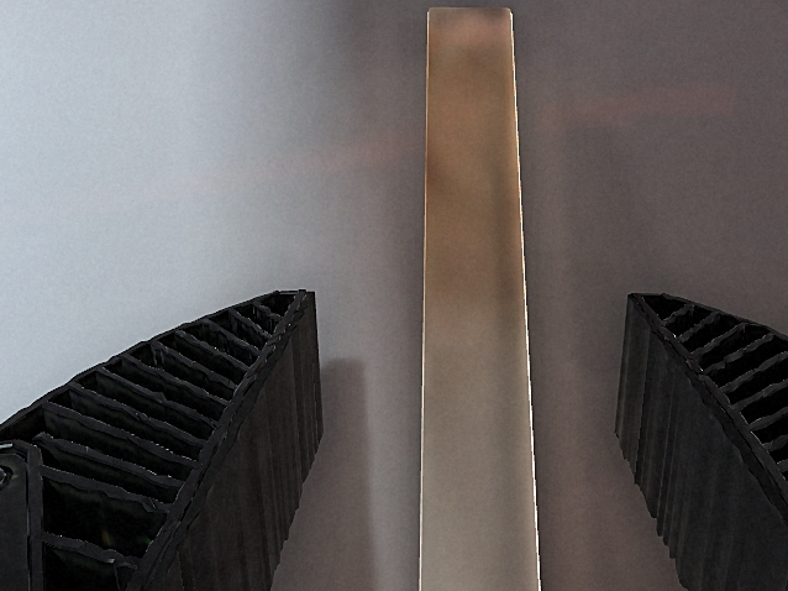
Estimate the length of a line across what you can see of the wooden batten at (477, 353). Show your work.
Actual span ≈ 1.7 cm
Edge pixels: (422, 353), (528, 353)
Span in the image = 528 − 422 = 106 px
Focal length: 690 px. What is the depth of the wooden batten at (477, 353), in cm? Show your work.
Depth = focal length × actual span ÷ span in the image = 690 × 1.7 ÷ 106 = 11.1 cm
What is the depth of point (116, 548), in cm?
6.4
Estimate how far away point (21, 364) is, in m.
0.130
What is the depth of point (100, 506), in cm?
6.3
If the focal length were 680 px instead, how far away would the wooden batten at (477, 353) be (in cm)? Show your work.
Depth = focal length × actual span ÷ span in the image = 680 × 1.7 ÷ 106 = 10.9 cm
